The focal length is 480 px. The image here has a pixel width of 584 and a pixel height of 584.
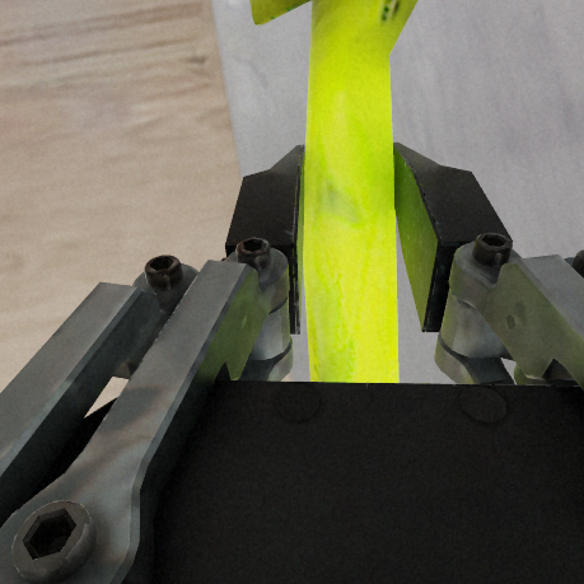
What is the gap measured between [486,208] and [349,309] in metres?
0.045

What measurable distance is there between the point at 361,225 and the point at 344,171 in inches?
0.55

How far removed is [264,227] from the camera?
3.27 inches

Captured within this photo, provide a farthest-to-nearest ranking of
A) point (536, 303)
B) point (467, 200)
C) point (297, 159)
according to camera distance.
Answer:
point (297, 159), point (467, 200), point (536, 303)

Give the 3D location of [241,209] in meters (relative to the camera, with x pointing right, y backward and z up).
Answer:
(-0.009, -0.088, 0.015)

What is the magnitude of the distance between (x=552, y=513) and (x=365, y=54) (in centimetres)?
10.6

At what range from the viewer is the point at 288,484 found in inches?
1.74

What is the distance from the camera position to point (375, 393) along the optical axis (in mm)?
52

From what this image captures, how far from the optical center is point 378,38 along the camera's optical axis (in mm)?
115

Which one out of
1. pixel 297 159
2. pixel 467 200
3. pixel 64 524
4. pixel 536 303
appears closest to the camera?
pixel 64 524

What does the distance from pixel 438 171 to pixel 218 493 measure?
0.078m

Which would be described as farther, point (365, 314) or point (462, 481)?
point (365, 314)

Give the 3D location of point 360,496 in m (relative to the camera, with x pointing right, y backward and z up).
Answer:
(0.006, -0.043, -0.018)

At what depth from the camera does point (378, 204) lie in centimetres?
11.8

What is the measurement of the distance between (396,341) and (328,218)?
0.037m

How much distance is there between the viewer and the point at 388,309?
0.123 metres

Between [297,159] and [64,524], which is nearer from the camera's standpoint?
[64,524]

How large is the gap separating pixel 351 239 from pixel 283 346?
4.7 centimetres

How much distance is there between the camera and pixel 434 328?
90 millimetres

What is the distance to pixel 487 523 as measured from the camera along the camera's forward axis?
0.135ft

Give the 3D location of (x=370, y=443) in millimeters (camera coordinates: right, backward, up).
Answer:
(8, -47, -15)

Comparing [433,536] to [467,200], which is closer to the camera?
[433,536]

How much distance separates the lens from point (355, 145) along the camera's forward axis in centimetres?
11.6
